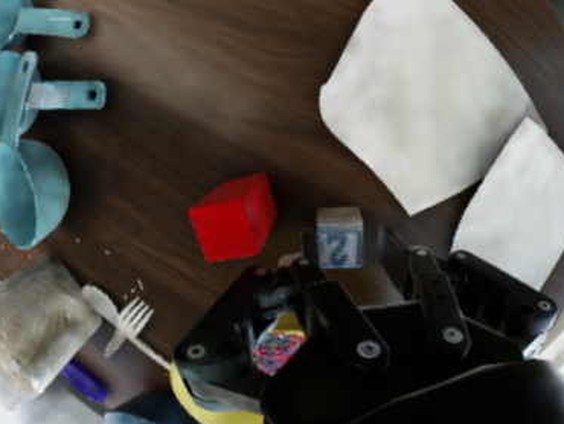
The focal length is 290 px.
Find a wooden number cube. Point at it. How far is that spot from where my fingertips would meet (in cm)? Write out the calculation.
Where the fingertips would meet: pixel (345, 239), depth ≈ 17.0 cm
Wooden number cube: pixel (337, 249), depth ≈ 16.5 cm
Forward = object depth - fingertip depth = 16.5 - 17.0 = -0.5 cm
Right of the fingertips ≈ -0.5 cm
Down from the fingertips ≈ 0.5 cm
Straight-line distance = √(forward² + right² + down²) = √((-0.5)² + (-0.5)² + 0.5²) = 0.9 cm
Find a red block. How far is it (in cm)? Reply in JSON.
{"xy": [233, 226], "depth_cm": 13.6}
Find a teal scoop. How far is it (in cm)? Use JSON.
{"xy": [29, 17], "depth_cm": 13.6}
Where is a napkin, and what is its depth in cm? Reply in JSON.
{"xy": [435, 112], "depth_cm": 15.7}
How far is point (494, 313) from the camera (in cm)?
10.2
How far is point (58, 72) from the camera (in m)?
0.176
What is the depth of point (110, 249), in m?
0.224
